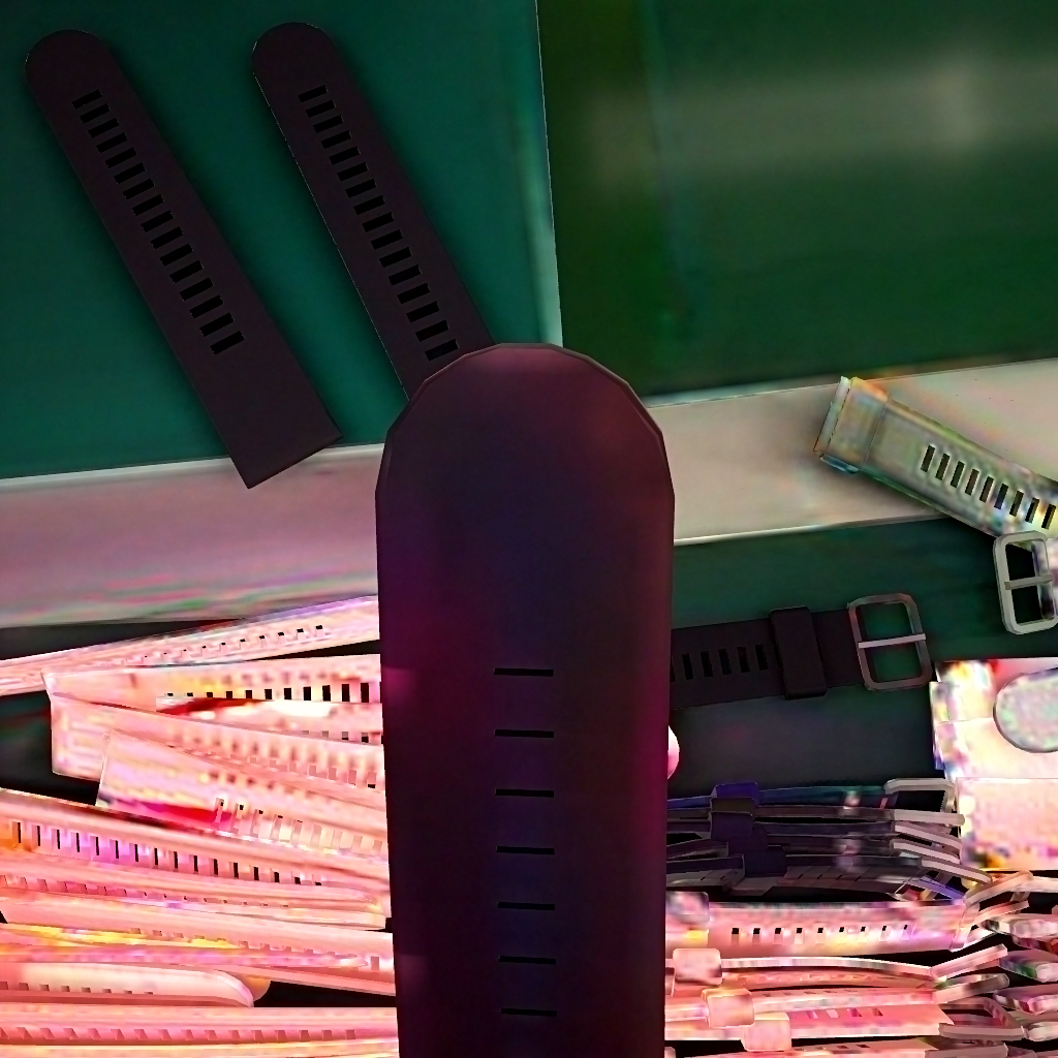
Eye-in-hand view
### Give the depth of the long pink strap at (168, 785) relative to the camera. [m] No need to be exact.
0.28 metres.

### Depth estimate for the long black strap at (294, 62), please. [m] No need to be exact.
0.27 metres.

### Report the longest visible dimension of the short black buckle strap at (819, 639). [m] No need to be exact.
0.07 metres.

